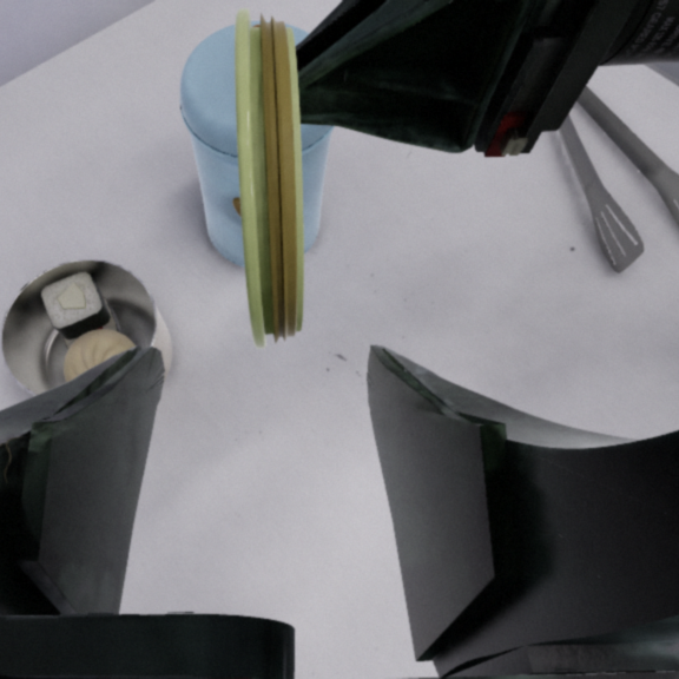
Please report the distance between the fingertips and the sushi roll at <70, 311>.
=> 299 mm
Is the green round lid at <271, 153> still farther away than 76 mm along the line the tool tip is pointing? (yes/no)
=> no
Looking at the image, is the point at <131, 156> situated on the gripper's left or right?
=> left
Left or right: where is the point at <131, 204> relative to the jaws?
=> left
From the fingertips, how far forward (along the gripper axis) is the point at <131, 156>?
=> 371 mm
